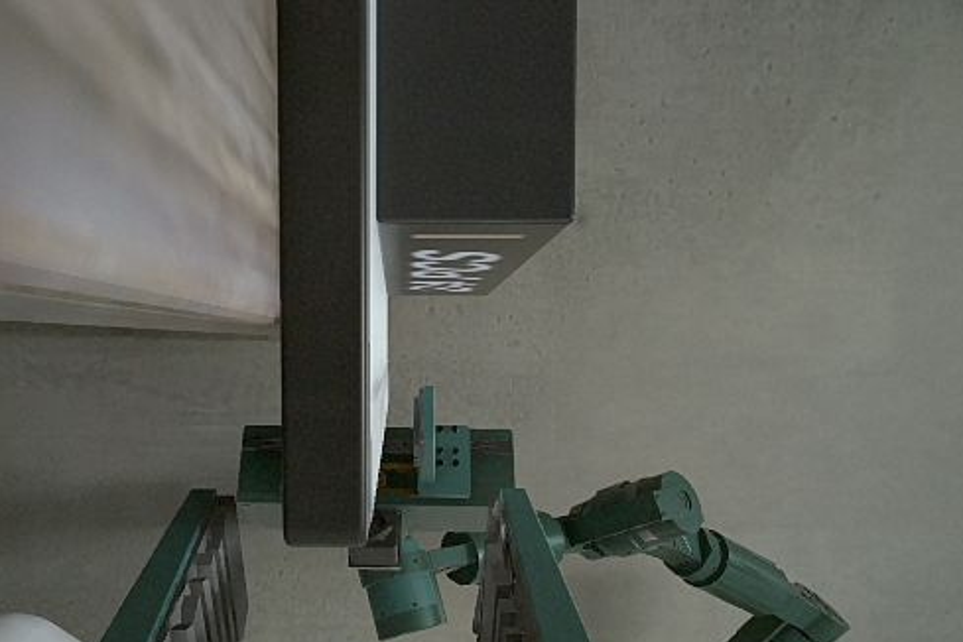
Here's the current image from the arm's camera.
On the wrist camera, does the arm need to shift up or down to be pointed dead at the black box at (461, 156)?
Up
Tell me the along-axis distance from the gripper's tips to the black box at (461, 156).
49 millimeters
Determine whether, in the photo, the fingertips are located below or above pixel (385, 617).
Above
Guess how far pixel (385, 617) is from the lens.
528 millimeters
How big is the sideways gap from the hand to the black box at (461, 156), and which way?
Right: 19 millimeters
